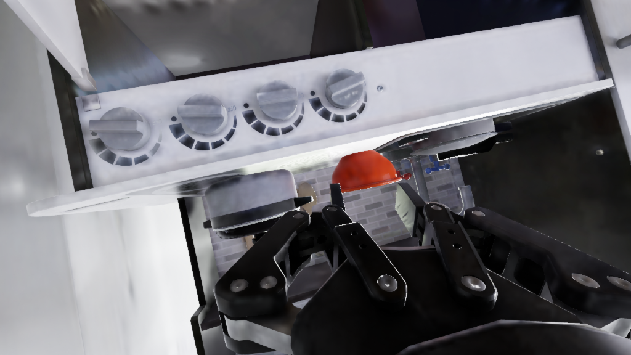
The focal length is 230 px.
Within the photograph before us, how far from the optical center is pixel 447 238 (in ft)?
0.295

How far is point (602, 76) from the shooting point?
0.291 m

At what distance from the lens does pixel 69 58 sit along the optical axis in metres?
0.191

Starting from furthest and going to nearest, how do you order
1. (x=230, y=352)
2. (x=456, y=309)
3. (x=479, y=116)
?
(x=230, y=352)
(x=479, y=116)
(x=456, y=309)

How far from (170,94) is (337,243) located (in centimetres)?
22.8

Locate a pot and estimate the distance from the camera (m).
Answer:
(256,205), 0.273 m

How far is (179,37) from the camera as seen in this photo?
0.388 m

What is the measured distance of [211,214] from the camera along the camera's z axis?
0.292 m

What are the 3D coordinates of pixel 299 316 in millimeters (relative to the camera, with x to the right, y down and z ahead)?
(-5, 42, 70)

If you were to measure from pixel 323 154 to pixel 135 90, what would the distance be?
198 millimetres

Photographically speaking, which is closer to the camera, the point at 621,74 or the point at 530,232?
the point at 530,232

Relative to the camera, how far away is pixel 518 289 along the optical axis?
0.074 meters

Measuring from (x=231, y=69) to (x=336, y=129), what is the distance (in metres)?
0.377

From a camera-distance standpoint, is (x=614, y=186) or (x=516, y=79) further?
(x=614, y=186)

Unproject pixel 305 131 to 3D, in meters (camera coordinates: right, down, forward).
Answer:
(-0.010, -0.048, 0.243)

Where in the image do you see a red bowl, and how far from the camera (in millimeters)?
[351, 171], 318 millimeters

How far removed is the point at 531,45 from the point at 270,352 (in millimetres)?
659

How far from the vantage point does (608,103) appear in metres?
0.291

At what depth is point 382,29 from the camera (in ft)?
1.819
